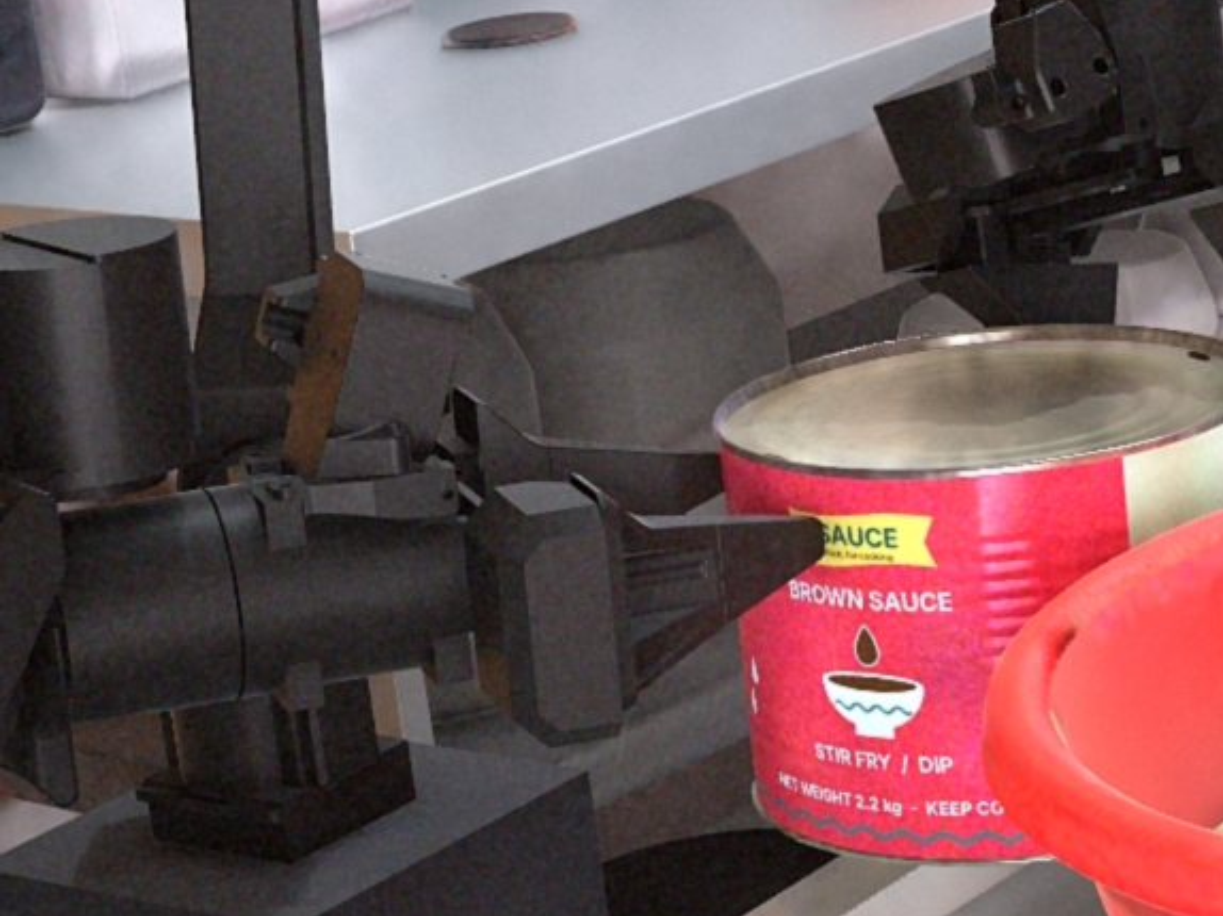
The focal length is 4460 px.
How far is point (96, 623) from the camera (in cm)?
115.6
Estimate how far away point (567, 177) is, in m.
2.145
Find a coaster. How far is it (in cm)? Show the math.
Location: (512, 33)
Opposite edges: (441, 40), (576, 20)
Size in the image = √((576 − 441)² + (40 − 20)²) = 136 px
Real size ≈ 7.6 cm
Distance = focal length × real size ÷ size in the image = 4460 × 7.6 ÷ 136 = 249.2 cm
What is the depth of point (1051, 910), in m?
1.265
